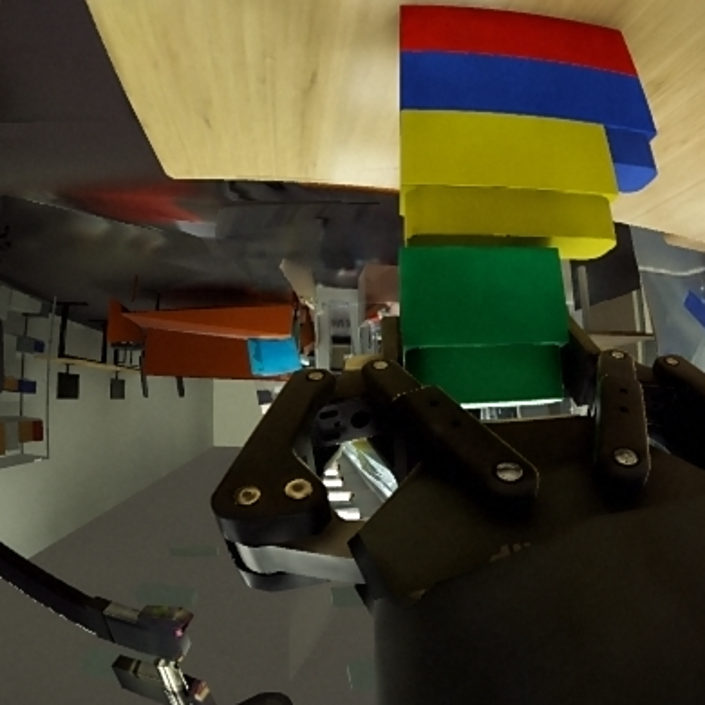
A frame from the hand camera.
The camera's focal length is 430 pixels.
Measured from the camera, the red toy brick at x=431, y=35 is 0.16 m away.
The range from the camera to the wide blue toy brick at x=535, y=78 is 0.16 m.
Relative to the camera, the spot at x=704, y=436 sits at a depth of 0.09 m.
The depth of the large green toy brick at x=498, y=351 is 0.15 m.
